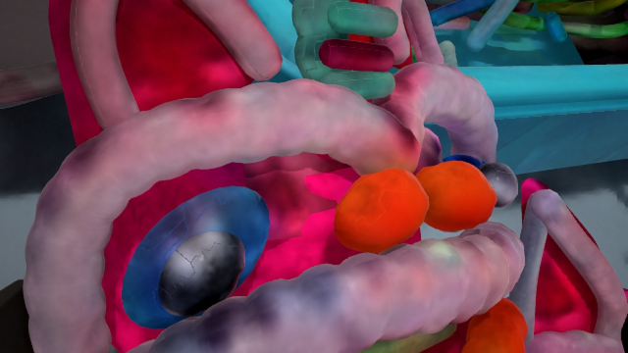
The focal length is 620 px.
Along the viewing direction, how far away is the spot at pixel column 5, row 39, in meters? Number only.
0.196
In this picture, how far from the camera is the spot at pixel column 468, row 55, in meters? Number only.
0.287
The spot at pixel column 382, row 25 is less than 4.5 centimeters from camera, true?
no
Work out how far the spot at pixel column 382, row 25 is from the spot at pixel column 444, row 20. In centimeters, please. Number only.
15.0
